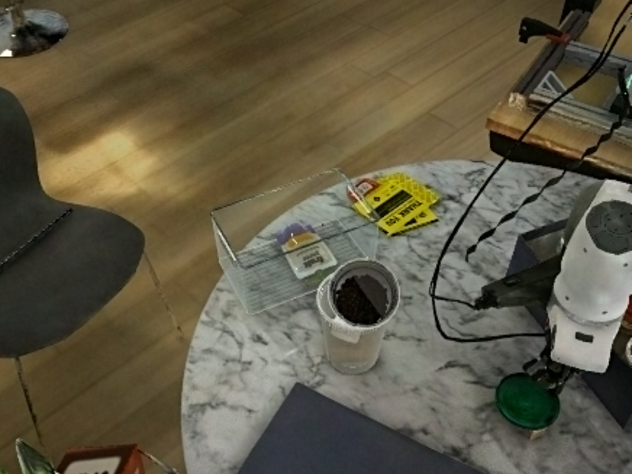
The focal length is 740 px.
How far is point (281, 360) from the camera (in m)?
1.20
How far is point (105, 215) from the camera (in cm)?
188.5
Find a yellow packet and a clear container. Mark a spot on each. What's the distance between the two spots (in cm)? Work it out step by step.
Yellow packet: pixel (413, 196), depth ≈ 144.9 cm
Clear container: pixel (300, 203), depth ≈ 135.3 cm
Offset across the image ≈ 22.6 cm
Depth offset = 144.9 - 135.3 = 9.6 cm
Total distance = √(offset across the image² + depth offset²) = √(22.6² + 9.6²) = 24.6 cm
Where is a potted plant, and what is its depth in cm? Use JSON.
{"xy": [36, 468], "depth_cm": 74.2}
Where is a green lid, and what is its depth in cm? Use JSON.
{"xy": [538, 413], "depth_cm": 106.9}
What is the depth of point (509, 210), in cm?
141.7
